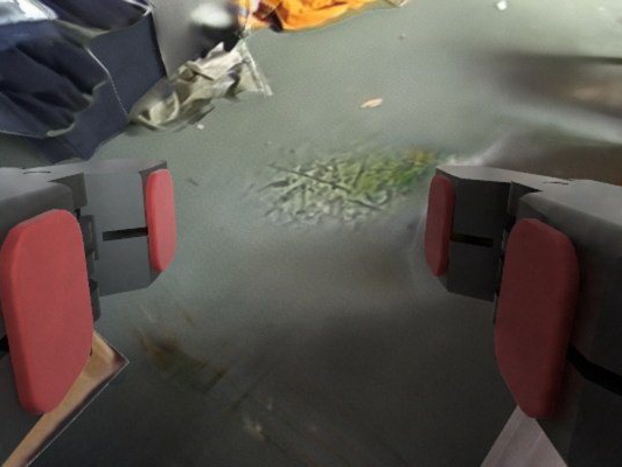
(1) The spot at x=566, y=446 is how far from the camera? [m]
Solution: 0.065 m
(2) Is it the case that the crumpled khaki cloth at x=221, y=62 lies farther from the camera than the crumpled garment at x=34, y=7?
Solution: yep
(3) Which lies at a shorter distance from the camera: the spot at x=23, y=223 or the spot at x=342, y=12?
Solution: the spot at x=23, y=223
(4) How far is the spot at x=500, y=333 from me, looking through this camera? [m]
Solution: 0.090 m
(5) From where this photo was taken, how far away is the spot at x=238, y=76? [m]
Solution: 0.943 m
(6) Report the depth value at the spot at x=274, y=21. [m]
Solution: 1.039 m
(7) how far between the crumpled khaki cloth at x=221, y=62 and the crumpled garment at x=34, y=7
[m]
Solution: 0.413 m
